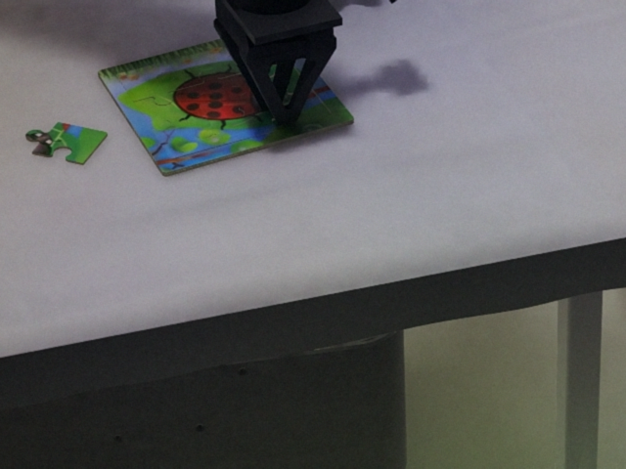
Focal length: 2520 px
Input: Which is closer: the spot at pixel [482, 275], the spot at pixel [44, 443]?
Output: The spot at pixel [482, 275]
Input: Between the ladybug puzzle board at [318, 117] and the spot at pixel [400, 341], which is at greater depth?
Output: The spot at pixel [400, 341]
Input: Give the depth of the spot at pixel [259, 325] relative to the camera. Give it in m. A rough figure will do.
Output: Around 1.7 m
Input: When you look at this photo, can you tell me which of the two, the spot at pixel [208, 450] or the spot at pixel [290, 330], is positioned farther away from the camera that took it?
Output: The spot at pixel [208, 450]
Input: Calculate the distance from the spot at pixel [400, 341] to the spot at pixel [284, 80]. Give it in m. A rough figure will do.
Output: Around 0.7 m
Input: Not the pixel distance, the real one: how far is the spot at pixel [44, 443] from the ladybug puzzle board at [318, 117] in m? A rough figure will do.
Output: Around 0.7 m
Input: Give me the depth of the spot at pixel [284, 80]. Give it in m. A rough figure will do.
Output: Around 1.8 m
